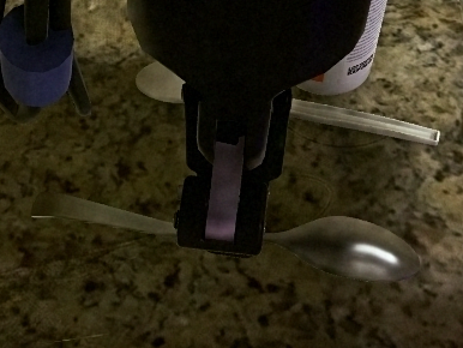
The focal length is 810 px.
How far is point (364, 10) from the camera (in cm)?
23.1
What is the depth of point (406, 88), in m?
0.450
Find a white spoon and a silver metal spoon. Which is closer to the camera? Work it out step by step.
White spoon: at (342, 119), depth ≈ 43.6 cm
Silver metal spoon: at (372, 263), depth ≈ 33.6 cm
Depths: 33.6 < 43.6
Closer: silver metal spoon
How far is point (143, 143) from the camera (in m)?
0.439
